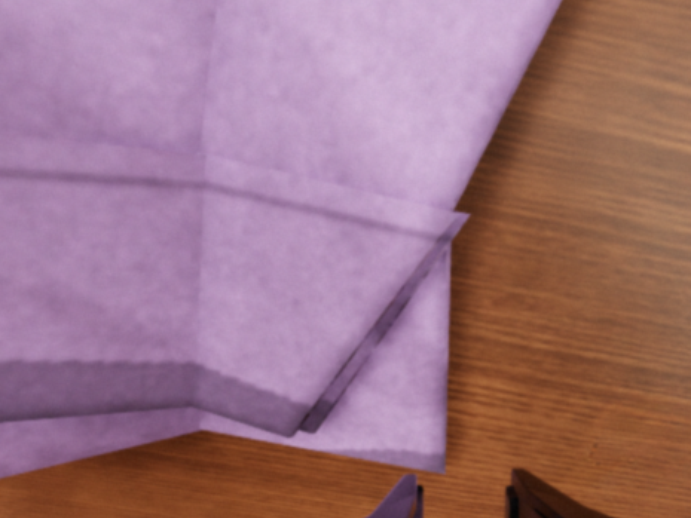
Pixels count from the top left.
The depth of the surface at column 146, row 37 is 9.1 centimeters.
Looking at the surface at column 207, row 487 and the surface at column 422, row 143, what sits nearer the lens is the surface at column 422, row 143.
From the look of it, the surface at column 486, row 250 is 11.7 centimeters from the camera.
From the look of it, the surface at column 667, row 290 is 11.2 centimeters from the camera.
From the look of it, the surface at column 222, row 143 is 10.2 centimeters from the camera.
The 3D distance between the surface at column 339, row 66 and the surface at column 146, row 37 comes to 3.5 centimeters.
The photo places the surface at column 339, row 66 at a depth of 9.3 centimeters.
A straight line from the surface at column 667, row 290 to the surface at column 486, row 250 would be 5.3 centimeters long.
